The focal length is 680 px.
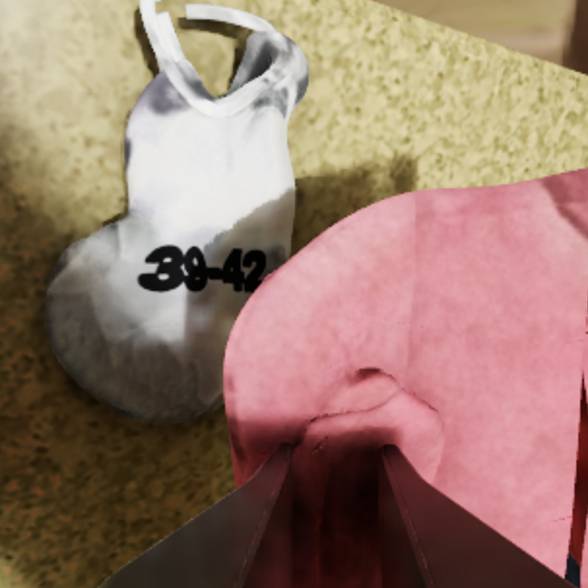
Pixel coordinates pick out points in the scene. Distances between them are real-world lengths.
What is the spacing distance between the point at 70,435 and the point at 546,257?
190 millimetres

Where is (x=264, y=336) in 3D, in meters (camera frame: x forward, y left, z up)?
(0.152, 0.006, -0.009)

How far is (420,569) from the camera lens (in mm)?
100

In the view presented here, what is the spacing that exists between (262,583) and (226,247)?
0.138m

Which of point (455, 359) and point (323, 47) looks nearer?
point (455, 359)

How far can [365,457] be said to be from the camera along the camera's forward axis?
0.155 m

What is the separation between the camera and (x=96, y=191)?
240 mm

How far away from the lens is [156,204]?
0.707 feet

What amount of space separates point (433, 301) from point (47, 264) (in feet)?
0.473

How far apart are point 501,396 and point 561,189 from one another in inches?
1.93

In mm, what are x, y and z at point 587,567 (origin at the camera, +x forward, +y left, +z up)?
(172, -74, -68)

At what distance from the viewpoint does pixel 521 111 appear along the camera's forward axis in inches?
12.29

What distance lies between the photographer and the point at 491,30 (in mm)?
550

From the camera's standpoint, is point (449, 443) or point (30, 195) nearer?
point (449, 443)

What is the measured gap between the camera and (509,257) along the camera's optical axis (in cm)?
15.2

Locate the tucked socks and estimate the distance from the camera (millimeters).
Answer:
[152,299], 226 millimeters

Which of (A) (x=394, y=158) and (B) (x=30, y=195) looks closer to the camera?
(B) (x=30, y=195)

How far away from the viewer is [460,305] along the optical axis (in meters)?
0.156
